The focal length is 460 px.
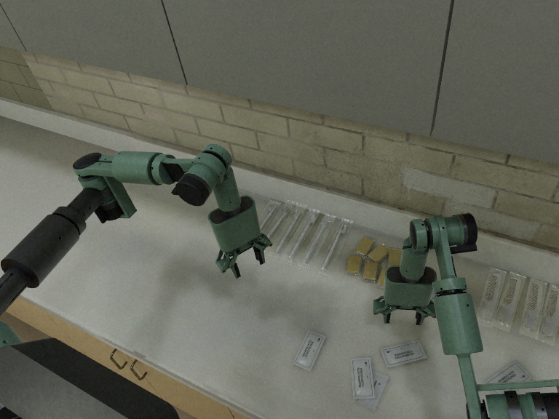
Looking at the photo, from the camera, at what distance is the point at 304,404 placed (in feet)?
3.33

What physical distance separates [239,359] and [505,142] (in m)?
0.78

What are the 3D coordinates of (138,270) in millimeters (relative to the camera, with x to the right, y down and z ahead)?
(-402, 175, 1319)

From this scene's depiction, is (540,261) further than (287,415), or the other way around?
(540,261)

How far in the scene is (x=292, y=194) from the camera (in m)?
1.39

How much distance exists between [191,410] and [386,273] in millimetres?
1106

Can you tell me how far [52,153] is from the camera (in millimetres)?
1744

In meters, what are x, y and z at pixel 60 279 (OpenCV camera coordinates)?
(-0.629, 0.202, 1.330)

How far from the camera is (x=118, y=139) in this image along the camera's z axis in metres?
1.64

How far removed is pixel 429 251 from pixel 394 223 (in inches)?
4.66

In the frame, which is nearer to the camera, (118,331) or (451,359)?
(451,359)

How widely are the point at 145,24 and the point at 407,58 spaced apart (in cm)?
41.8

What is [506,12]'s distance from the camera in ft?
1.54

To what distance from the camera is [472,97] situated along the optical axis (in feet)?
1.82

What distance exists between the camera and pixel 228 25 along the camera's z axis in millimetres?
651

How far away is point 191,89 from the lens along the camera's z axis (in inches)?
51.07

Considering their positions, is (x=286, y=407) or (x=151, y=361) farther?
(x=151, y=361)
